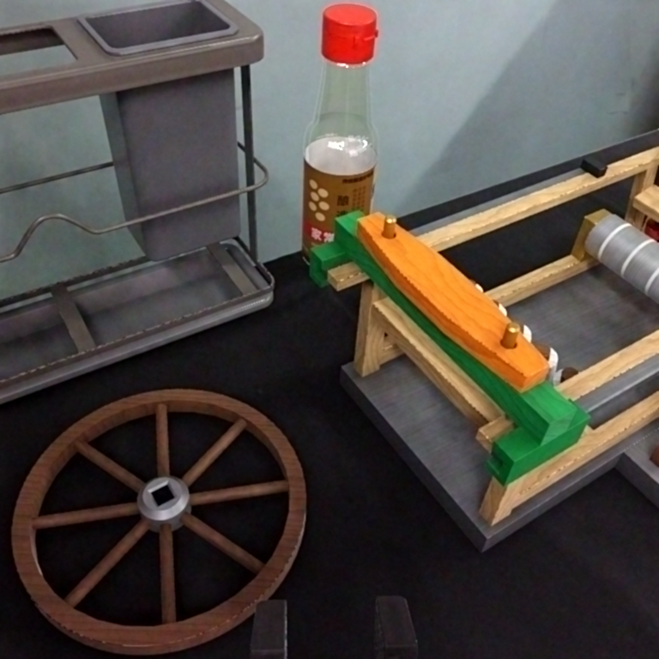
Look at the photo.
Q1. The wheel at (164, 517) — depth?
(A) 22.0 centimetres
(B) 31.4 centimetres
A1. (B)

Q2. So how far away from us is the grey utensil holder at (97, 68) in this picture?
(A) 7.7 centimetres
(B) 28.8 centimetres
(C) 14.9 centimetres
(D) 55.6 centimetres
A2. (B)

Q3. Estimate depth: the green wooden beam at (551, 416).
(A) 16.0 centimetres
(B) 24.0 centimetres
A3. (B)

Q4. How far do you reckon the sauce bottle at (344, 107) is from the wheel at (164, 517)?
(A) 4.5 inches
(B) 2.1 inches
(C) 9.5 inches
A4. (C)

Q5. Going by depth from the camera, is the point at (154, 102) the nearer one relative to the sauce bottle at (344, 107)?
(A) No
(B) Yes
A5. (B)

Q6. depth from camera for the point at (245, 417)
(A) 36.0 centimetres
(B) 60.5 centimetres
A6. (A)

